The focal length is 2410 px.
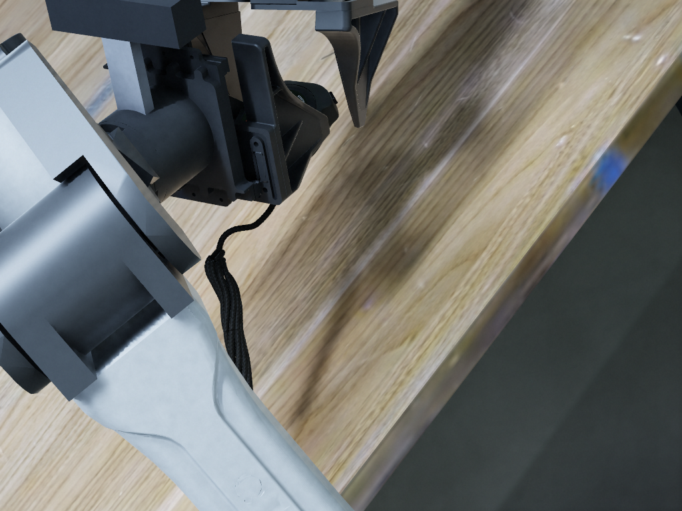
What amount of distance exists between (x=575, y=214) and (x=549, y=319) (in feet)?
4.08

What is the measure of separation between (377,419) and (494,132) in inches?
8.70

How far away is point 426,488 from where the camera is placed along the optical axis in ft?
8.60

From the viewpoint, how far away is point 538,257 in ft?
4.74

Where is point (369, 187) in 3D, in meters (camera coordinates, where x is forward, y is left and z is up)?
(1.554, -0.019, 0.044)

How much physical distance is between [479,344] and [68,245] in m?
0.50

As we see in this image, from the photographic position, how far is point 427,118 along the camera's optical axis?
1569 millimetres

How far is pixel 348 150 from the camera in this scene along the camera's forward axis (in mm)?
1592

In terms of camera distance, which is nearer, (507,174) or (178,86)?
(178,86)

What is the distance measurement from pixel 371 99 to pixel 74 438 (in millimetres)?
301

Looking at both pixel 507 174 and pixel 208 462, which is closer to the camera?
pixel 208 462

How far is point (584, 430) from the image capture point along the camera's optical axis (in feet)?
8.38

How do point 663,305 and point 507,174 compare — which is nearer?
point 507,174

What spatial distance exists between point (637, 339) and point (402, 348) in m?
1.20

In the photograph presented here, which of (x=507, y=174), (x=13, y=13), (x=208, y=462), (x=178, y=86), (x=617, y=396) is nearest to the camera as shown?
(x=208, y=462)

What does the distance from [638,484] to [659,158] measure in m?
0.46

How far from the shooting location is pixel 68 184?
3.245 ft

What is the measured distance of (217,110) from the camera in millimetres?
1353

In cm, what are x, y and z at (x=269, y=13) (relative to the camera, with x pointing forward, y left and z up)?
(174.6, 5.2, 17.5)

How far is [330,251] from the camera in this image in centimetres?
153.3

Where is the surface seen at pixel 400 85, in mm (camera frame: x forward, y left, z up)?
(1607, -40, 113)

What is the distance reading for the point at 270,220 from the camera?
158.7 cm

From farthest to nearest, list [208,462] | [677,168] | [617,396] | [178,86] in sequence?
[677,168]
[617,396]
[178,86]
[208,462]
